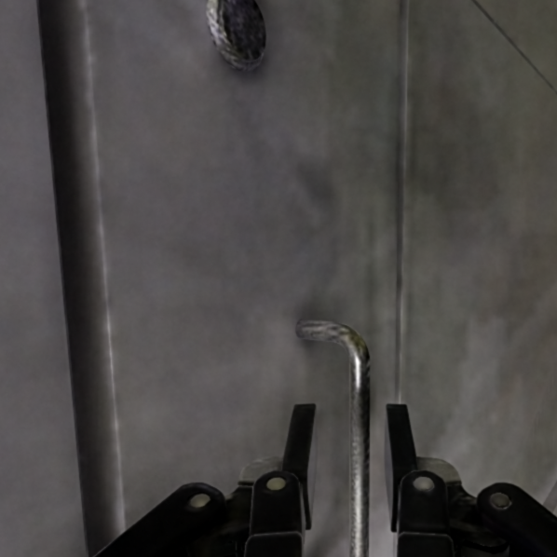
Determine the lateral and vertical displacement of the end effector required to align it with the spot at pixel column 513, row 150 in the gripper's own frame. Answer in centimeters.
right by 12.2 cm / up by 6.3 cm
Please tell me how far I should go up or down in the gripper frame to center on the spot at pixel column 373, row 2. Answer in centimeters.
up by 13.8 cm
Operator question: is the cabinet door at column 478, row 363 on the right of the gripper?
yes
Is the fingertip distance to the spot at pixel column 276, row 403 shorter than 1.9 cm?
no
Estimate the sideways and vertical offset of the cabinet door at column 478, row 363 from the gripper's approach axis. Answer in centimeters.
right by 9.0 cm / down by 7.3 cm
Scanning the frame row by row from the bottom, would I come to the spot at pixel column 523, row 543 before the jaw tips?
yes
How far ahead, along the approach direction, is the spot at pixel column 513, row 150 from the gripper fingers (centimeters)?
27.6 cm
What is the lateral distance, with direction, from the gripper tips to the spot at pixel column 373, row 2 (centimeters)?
right by 1.0 cm
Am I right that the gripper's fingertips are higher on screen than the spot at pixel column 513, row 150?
no
